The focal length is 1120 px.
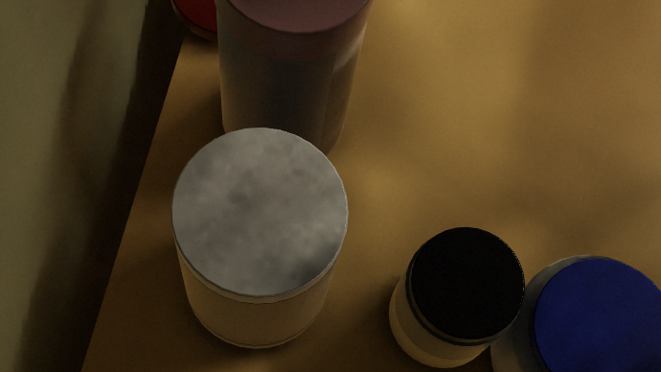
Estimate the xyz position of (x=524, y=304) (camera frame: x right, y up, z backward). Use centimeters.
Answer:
(10.3, -6.3, -59.5)

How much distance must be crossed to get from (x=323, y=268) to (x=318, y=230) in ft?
0.06

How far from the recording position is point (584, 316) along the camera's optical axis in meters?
0.58

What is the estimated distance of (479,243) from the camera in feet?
1.90

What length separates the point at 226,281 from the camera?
513 mm

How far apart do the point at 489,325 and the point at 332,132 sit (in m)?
0.15

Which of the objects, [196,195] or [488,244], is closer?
[196,195]

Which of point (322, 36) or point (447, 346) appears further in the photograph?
point (447, 346)

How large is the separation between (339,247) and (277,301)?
39 mm

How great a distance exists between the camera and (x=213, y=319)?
0.59 m

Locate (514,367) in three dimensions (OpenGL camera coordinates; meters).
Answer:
(0.099, -0.097, -0.599)

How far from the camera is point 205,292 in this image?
542mm

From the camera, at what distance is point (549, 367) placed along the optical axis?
0.57 meters

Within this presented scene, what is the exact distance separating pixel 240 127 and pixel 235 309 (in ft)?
0.41

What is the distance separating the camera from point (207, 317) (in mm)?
604

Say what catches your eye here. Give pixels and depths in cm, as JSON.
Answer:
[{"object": "jar", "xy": [461, 285], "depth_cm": 57.3}]

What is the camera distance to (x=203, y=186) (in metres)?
0.53

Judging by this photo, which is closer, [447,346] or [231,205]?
[231,205]
